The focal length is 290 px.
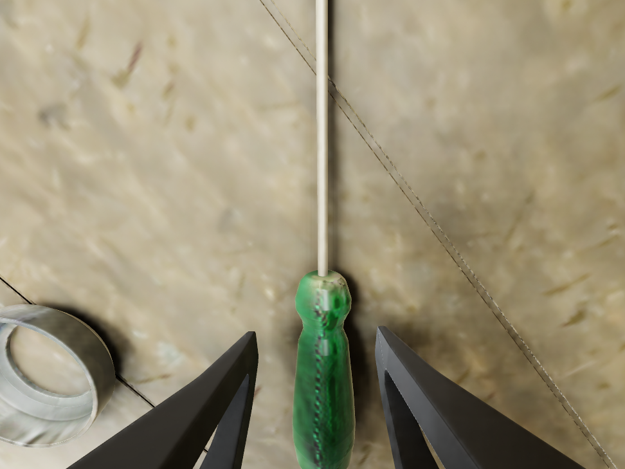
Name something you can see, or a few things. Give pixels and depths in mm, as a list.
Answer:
- green handled screwdriver [330,295]: 100 mm
- grey ring [29,405]: 133 mm

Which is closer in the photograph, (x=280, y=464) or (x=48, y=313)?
(x=48, y=313)

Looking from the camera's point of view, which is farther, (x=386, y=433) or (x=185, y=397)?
(x=386, y=433)

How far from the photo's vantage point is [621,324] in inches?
4.75

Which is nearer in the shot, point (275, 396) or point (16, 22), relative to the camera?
point (16, 22)

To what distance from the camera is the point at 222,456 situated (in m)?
0.083

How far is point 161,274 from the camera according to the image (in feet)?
0.392

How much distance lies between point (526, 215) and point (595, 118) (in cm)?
3.8

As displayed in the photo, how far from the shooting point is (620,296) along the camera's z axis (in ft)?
0.385

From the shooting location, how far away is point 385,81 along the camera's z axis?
0.323 ft

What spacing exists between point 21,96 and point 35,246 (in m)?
0.056

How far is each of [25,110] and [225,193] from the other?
0.247ft

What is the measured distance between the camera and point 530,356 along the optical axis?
127mm

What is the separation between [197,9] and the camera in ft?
0.309

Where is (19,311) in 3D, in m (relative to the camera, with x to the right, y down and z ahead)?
(-0.113, 0.030, 0.111)

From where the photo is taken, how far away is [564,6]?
9.2 centimetres

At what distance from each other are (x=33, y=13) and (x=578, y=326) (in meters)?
0.234

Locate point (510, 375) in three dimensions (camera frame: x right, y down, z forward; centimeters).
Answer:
(8.9, 6.3, 12.9)
